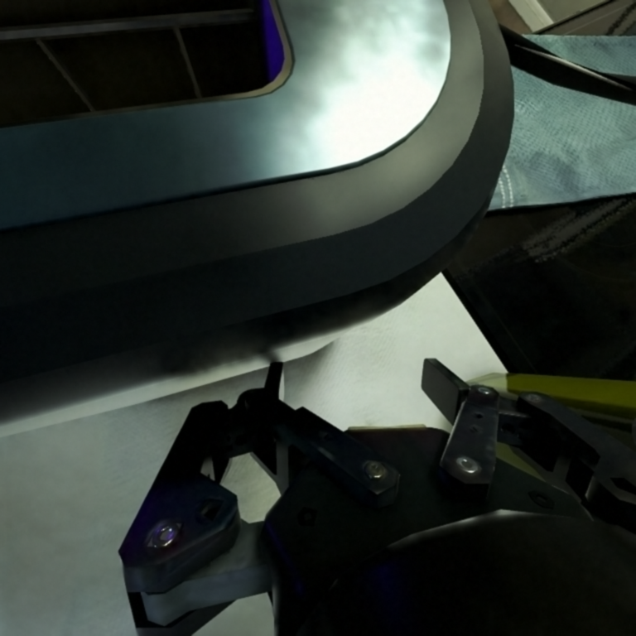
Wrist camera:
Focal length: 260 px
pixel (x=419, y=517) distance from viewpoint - 62 millimeters
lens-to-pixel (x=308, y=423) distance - 86 millimeters
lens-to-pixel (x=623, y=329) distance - 265 millimeters
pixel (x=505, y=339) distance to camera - 248 millimeters
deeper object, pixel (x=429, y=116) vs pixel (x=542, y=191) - Pixel (x=542, y=191)
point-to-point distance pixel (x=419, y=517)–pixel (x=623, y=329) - 357 millimeters
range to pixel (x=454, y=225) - 45 millimeters
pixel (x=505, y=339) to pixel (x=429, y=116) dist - 266 millimeters
